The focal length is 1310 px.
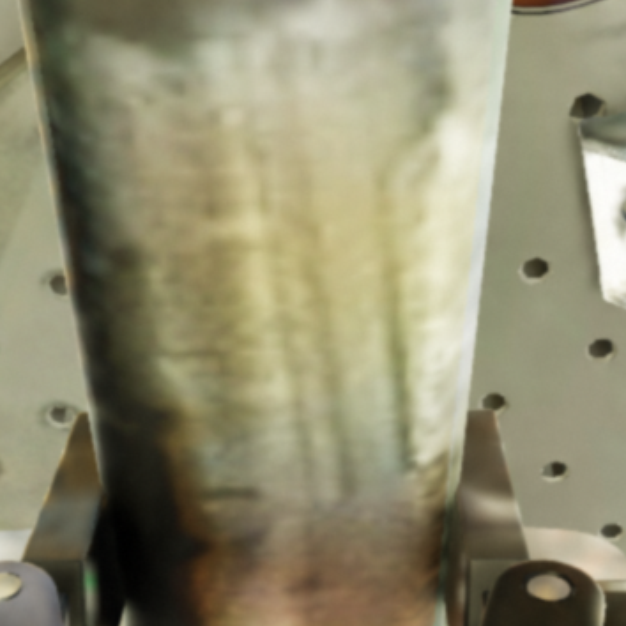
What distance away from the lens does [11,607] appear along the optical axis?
133 millimetres

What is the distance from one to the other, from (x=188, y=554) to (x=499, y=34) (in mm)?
77

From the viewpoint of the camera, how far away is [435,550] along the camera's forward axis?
6.38 inches

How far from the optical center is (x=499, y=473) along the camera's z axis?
0.161m

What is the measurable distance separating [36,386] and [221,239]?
155 mm

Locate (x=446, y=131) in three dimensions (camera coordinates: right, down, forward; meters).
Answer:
(0.012, -0.016, 0.120)

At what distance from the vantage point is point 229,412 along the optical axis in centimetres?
14.4

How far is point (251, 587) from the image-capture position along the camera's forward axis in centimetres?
16.5

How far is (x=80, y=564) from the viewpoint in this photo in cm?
14.5

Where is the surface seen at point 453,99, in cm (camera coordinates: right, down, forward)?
(1.3, -1.9, 11.8)

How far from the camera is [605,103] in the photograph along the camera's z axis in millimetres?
227

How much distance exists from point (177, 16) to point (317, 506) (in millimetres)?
65

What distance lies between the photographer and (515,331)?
0.855ft

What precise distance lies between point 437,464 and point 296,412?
0.019 metres

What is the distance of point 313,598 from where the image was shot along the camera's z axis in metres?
0.166

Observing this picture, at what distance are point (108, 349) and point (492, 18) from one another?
0.174 ft

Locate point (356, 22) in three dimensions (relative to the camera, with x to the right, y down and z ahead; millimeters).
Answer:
(4, -25, 113)

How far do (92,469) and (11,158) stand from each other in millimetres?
92
